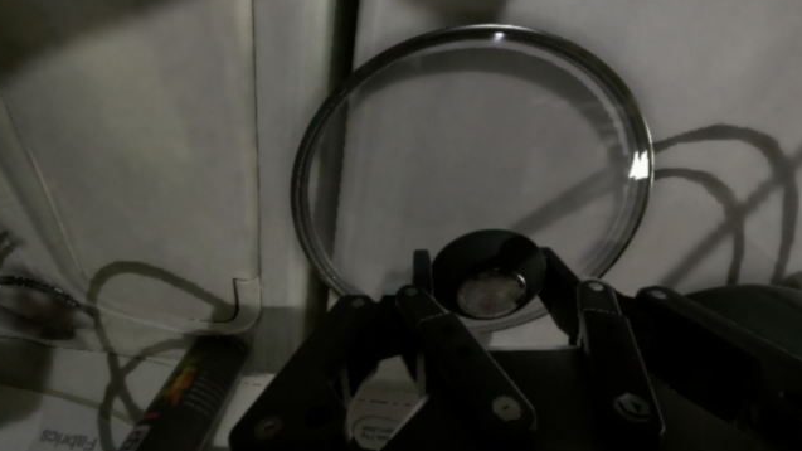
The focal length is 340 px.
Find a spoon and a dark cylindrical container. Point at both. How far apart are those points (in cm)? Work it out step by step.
Spoon: at (53, 308), depth: about 23.0 cm
Dark cylindrical container: at (159, 446), depth: about 19.0 cm
Gap in the image plane: about 12.3 cm
Depth gap = 23.0 - 19.0 = 4.0 cm
Total distance = sqrt(gap in the image plane^2 + depth gap^2) = sqrt(12.3^2 + 4.0^2) = 12.9 cm
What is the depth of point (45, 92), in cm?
14.4
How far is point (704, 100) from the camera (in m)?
0.165
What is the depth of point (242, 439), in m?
0.068
